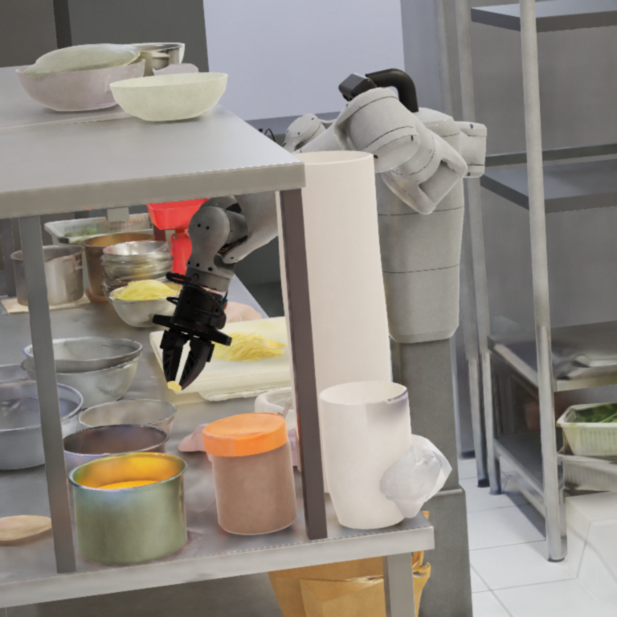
The nested steel bowl at (141, 263) lies at roughly 4.38 meters from the camera.
The jar at (261, 469) lies at roughly 2.82 meters from the camera.
Pixel (115, 330) lies at roughly 4.27 meters from the camera.
The large steel bowl at (84, 357) lies at roughly 3.78 meters from the camera.
Pixel (119, 339) lies at roughly 3.76 meters from the camera.
Pixel (142, 562) lies at roughly 2.77 meters from the camera.
Pixel (70, 438) is at a depth of 3.04 meters.
